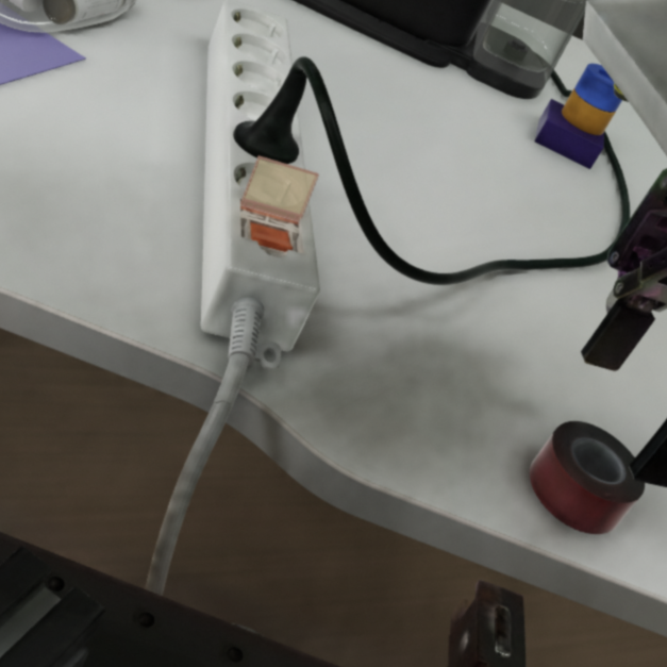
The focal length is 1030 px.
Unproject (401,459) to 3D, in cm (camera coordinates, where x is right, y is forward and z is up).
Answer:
(3.2, 49.0, -5.9)

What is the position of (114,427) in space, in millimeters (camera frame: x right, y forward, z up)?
(-303, 1454, -128)

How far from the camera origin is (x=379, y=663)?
132.8 centimetres

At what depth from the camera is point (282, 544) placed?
141.2 centimetres

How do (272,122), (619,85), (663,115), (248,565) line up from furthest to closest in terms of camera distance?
(248,565)
(272,122)
(619,85)
(663,115)

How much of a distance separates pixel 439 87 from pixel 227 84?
29.3cm

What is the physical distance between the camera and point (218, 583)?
4.353 feet

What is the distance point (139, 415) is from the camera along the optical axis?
58.59 inches

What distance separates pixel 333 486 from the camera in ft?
1.562

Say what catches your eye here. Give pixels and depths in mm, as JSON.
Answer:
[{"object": "black power cable", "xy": [624, 200], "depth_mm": 810}, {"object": "white power strip", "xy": [279, 294], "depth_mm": 487}, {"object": "light grey cable", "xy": [199, 462], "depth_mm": 465}]

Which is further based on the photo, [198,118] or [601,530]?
[198,118]

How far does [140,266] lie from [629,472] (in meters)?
0.265

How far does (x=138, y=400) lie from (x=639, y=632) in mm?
814

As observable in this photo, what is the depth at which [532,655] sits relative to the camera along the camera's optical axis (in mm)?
1431

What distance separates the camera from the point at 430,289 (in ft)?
2.005

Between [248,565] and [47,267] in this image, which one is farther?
[248,565]

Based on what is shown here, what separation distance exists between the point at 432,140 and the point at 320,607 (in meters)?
0.776

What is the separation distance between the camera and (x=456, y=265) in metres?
0.645
